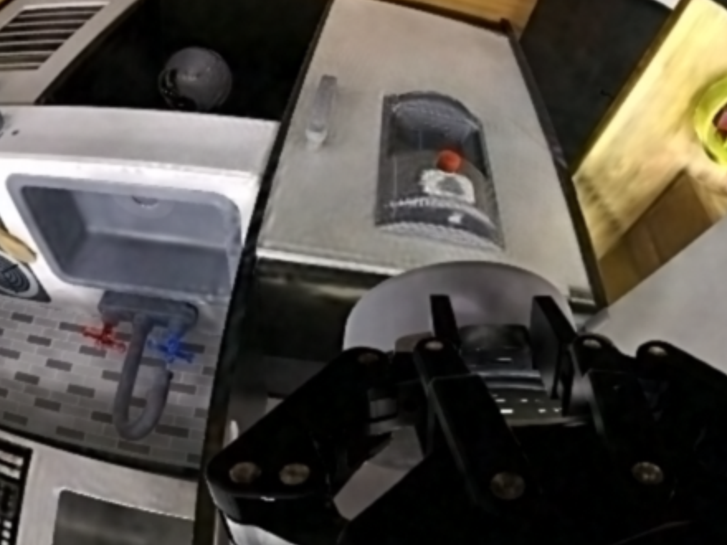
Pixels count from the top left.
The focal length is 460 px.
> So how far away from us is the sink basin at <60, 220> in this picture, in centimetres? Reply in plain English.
The sink basin at <60, 220> sits about 45.5 centimetres away.
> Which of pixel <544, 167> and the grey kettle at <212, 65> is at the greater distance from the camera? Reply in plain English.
The grey kettle at <212, 65> is the farther one.
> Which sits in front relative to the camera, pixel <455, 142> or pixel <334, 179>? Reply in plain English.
Pixel <334, 179> is closer to the camera.
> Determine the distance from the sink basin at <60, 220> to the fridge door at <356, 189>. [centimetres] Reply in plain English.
Around 35.4 centimetres.
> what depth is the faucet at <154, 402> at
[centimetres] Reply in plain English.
The faucet at <154, 402> sits about 40.8 centimetres away.
